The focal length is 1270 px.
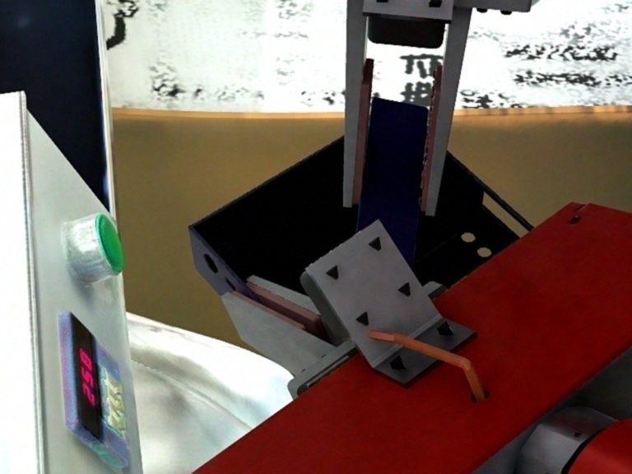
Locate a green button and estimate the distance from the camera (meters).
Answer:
[110,239], 0.552 meters

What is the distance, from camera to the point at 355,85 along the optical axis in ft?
1.483

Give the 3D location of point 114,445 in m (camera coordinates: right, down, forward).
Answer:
(-0.081, 0.084, 0.508)

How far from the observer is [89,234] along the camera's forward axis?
21.19 inches

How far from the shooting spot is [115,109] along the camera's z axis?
0.812 metres

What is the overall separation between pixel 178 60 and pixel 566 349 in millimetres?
572

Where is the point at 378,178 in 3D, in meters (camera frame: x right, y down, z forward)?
(0.024, -0.022, 0.486)

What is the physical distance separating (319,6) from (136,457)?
1.526 feet

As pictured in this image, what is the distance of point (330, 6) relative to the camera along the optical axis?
3.024ft

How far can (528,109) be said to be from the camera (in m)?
0.817

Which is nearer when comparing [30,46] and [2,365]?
[2,365]

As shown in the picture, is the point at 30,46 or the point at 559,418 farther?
the point at 30,46

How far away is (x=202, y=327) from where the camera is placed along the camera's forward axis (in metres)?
1.016

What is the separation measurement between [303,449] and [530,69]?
57.1cm

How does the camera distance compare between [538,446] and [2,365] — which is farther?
[2,365]

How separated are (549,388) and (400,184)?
172 millimetres

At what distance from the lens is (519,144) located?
0.839 meters

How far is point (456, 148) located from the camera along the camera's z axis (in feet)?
2.763
